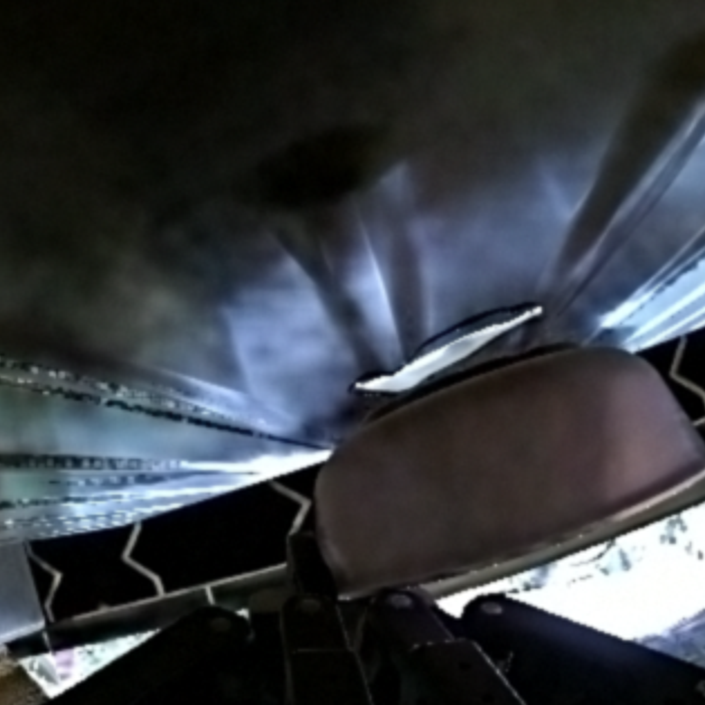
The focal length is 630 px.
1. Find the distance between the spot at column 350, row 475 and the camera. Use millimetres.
I'd estimate 136 millimetres.
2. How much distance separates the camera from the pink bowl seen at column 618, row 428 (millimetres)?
Estimated at 118 millimetres.
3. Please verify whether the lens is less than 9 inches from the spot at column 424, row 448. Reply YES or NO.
YES
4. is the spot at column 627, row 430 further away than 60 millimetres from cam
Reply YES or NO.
YES
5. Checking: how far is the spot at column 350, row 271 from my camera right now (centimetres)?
The depth is 5.3 centimetres.
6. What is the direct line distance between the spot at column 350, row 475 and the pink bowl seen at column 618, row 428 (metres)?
My estimate is 0.059 metres.
